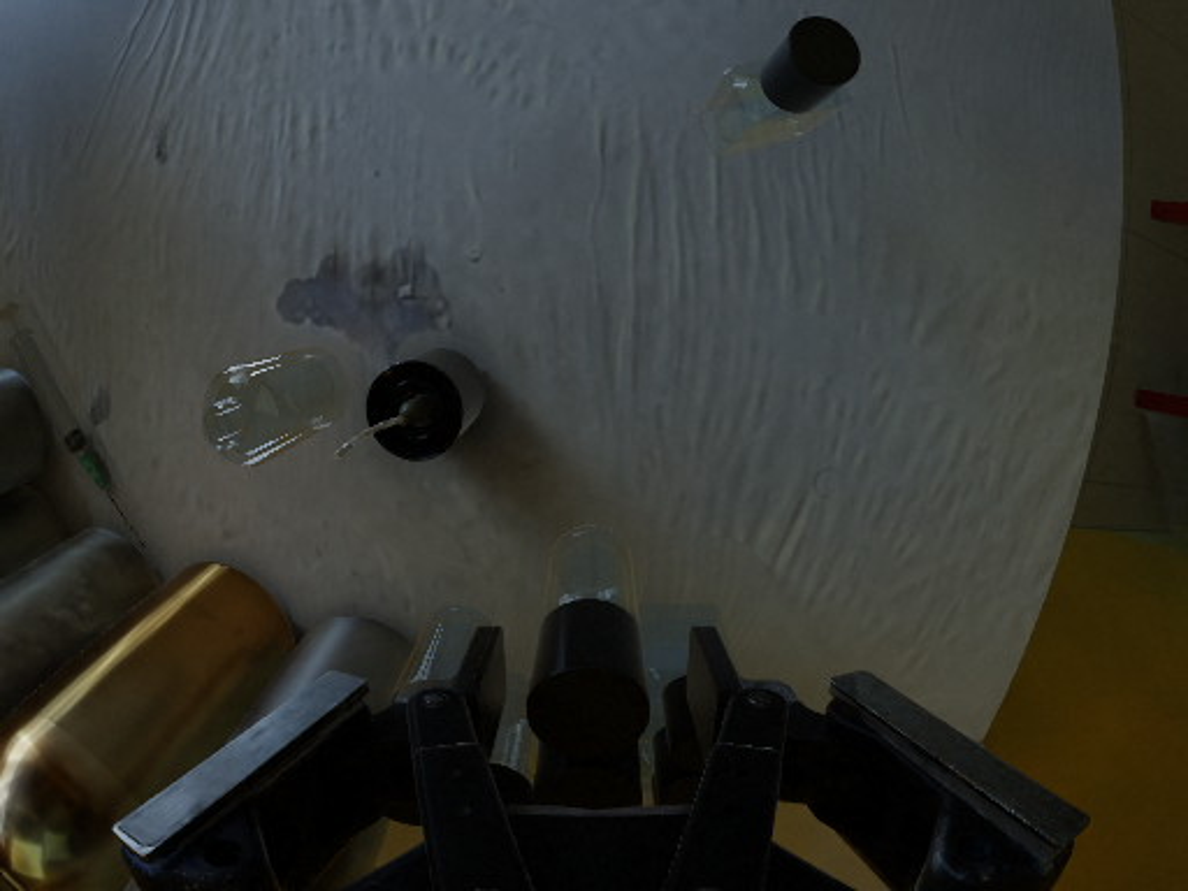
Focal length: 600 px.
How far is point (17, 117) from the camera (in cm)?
17.8
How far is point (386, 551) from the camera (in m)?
0.234
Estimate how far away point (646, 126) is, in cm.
19.2
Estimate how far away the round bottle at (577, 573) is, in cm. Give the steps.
True size ~ 2.9 cm
Endpoints: (547, 573), (633, 575)
Apparent size = sqrt((633 - 547)**2 + (575 - 573)**2) = 86 px
Distance from the camera = focal length * true size / apparent size = 600 * 2.9 / 86 = 20.2 cm
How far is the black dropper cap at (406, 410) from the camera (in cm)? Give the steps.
True size ~ 3.2 cm
Endpoints: (369, 390), (457, 438)
Apparent size = sqrt((457 - 369)**2 + (438 - 390)**2) = 100 px
Distance from the camera = focal length * true size / apparent size = 600 * 3.2 / 100 = 19.2 cm
